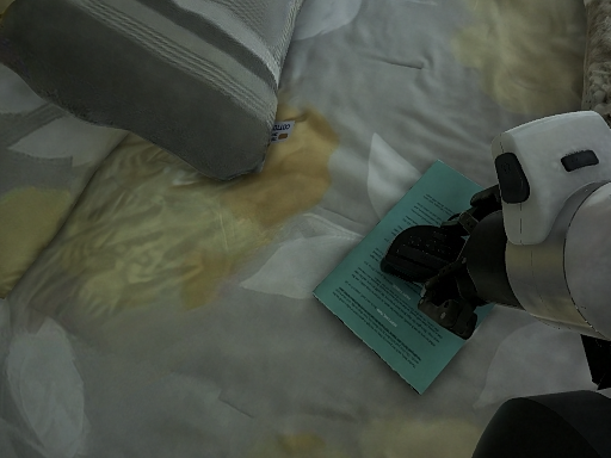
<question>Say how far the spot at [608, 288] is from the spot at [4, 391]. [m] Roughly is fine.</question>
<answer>0.65m</answer>
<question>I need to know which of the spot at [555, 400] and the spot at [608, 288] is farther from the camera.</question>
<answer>the spot at [608, 288]</answer>
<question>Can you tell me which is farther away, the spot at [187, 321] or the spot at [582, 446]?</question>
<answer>the spot at [187, 321]</answer>
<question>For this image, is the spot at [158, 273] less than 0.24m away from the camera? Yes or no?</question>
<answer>no</answer>
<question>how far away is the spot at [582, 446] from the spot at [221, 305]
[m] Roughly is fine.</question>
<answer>0.43m</answer>
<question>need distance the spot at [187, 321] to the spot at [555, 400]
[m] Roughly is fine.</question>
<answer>0.43m</answer>
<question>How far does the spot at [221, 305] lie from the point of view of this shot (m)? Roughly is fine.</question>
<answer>0.51m</answer>
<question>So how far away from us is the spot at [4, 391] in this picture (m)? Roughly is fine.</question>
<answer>0.52m</answer>
